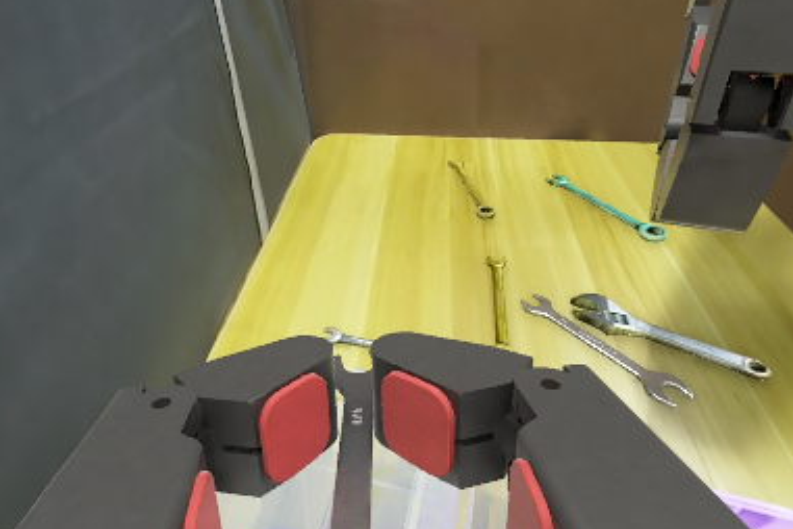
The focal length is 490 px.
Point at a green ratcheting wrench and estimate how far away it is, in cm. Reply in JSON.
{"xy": [644, 234], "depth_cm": 54.6}
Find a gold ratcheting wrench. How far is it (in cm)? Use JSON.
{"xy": [498, 309], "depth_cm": 46.4}
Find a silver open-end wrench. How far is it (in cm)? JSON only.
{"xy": [652, 382], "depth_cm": 39.1}
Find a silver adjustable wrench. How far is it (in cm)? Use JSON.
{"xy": [617, 323], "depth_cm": 43.7}
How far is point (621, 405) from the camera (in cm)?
13.9
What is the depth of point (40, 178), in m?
0.245
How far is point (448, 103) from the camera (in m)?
0.778
